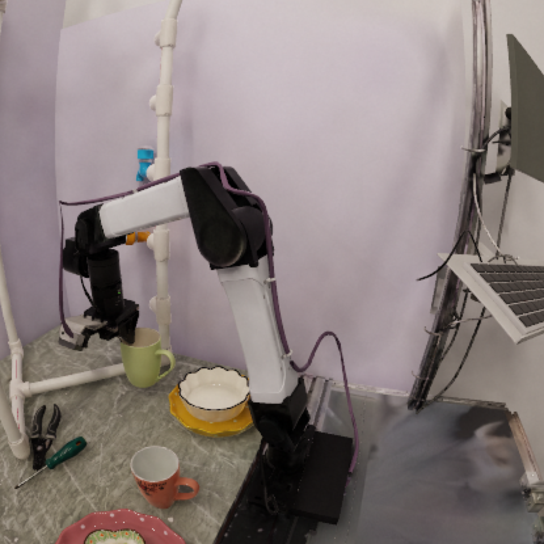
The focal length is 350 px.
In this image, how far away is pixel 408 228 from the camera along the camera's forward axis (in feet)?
2.207

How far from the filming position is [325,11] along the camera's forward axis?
58.0 cm

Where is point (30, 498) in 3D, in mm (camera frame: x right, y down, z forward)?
(-376, 355, 374)

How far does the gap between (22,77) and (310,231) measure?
81.5cm

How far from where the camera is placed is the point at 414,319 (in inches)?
28.31

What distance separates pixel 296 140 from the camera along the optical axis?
67.9 centimetres

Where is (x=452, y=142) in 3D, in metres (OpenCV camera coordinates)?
(0.360, -0.259, 0.602)

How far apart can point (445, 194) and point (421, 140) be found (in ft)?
0.379

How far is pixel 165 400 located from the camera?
0.670 meters

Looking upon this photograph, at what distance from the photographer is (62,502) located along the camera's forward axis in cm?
38.7

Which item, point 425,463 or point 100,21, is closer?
point 425,463

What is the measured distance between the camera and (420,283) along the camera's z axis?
696mm

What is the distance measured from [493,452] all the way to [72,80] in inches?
52.38

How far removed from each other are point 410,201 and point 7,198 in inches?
36.56

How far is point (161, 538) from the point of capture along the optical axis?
14.29 inches

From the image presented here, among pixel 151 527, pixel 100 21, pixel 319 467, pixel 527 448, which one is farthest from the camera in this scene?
pixel 100 21

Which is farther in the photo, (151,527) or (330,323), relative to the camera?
(330,323)
